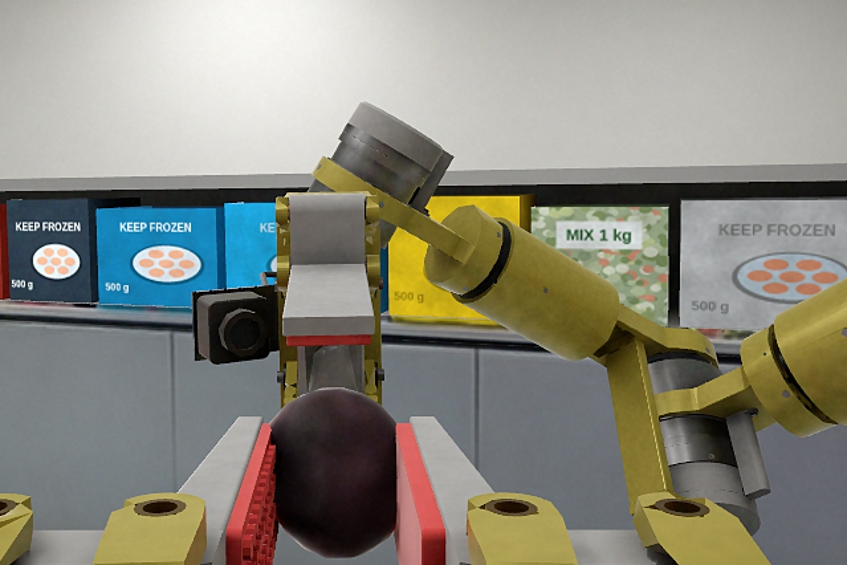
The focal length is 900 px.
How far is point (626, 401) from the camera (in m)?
0.645
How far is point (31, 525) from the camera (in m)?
0.102
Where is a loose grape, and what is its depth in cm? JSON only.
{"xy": [350, 488], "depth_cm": 15.5}
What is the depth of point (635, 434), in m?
0.624
